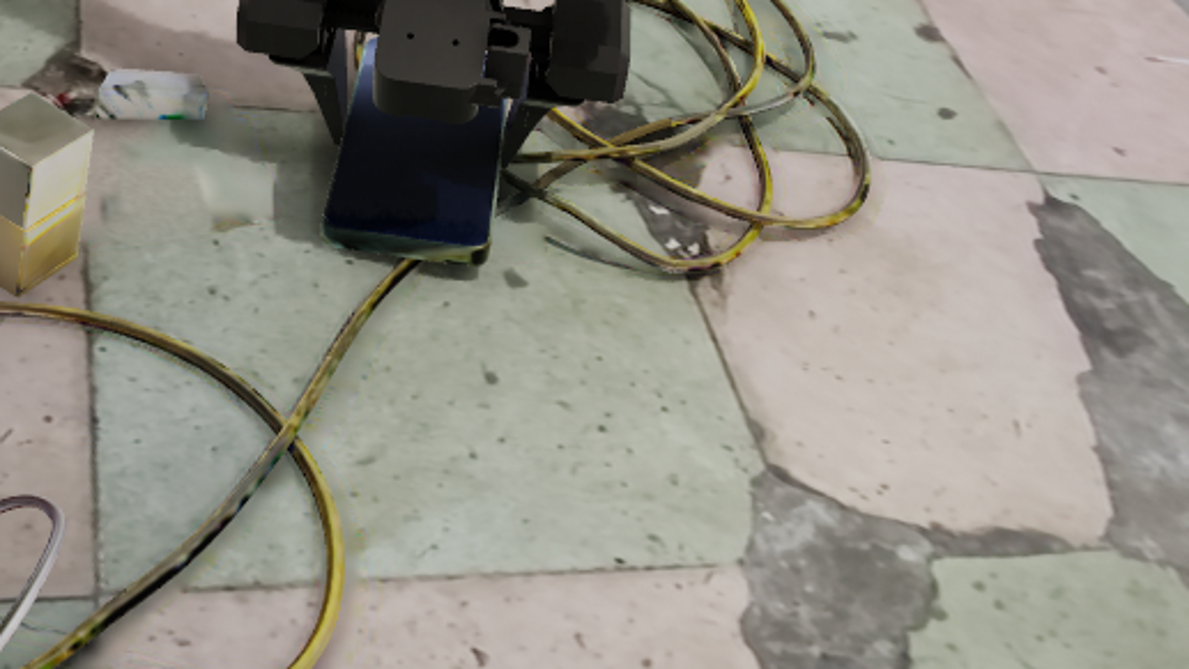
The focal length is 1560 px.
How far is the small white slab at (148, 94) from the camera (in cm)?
74.5
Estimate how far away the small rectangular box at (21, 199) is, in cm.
67.5
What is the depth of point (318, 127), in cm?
82.9
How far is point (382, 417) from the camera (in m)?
0.689
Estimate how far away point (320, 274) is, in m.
0.745
